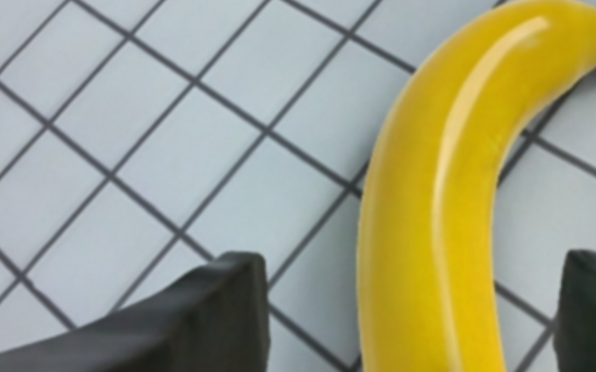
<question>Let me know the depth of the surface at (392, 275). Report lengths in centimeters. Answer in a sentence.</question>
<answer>The surface at (392, 275) appears at a camera distance of 13.5 centimetres.</answer>
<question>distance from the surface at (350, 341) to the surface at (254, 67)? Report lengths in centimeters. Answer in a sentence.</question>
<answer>In the real scene, the surface at (350, 341) and the surface at (254, 67) are separated by 11.1 centimetres, point to point.</answer>
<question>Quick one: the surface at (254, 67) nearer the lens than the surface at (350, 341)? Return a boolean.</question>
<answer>false</answer>
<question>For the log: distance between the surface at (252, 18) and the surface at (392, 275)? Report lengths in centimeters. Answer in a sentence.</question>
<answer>From the surface at (252, 18) to the surface at (392, 275) it is 13.7 centimetres.</answer>
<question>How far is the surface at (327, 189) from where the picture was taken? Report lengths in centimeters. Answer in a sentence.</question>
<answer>From the viewpoint of this photo, the surface at (327, 189) is 19.4 centimetres away.</answer>
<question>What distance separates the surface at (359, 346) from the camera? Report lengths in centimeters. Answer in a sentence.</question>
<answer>The surface at (359, 346) is at a depth of 16.8 centimetres.</answer>
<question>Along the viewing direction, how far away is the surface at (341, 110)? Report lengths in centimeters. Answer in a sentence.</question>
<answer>In camera coordinates, the surface at (341, 110) has a depth of 20.5 centimetres.</answer>
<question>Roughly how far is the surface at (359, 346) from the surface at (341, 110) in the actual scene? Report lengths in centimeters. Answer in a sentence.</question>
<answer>A straight line from the surface at (359, 346) to the surface at (341, 110) would be 8.4 centimetres long.</answer>
